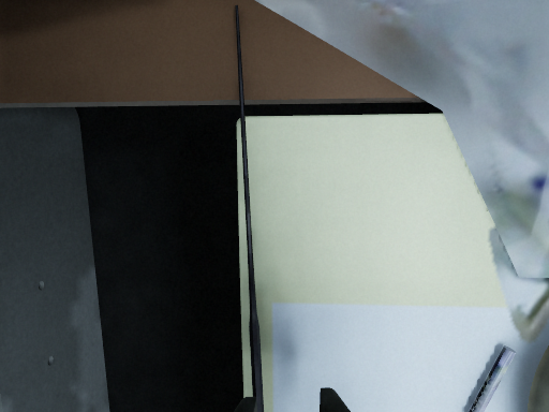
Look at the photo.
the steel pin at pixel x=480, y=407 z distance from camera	11.8 centimetres
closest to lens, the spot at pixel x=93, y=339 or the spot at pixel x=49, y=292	the spot at pixel x=49, y=292
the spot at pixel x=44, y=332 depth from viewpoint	45.2 centimetres
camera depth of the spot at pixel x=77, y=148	52.6 centimetres
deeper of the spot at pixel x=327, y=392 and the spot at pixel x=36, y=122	the spot at pixel x=36, y=122
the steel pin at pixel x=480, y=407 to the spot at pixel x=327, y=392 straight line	4.8 centimetres
